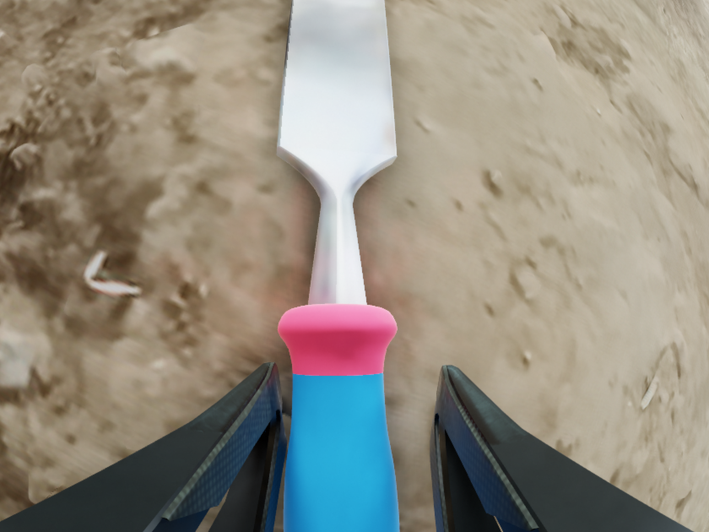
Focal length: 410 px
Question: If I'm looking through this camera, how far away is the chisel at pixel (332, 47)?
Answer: 11.7 centimeters

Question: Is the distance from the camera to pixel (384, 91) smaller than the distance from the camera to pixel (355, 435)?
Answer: no

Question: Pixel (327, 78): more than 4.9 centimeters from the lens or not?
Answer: yes

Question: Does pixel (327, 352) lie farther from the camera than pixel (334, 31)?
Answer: no

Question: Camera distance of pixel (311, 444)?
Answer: 8.6 centimeters

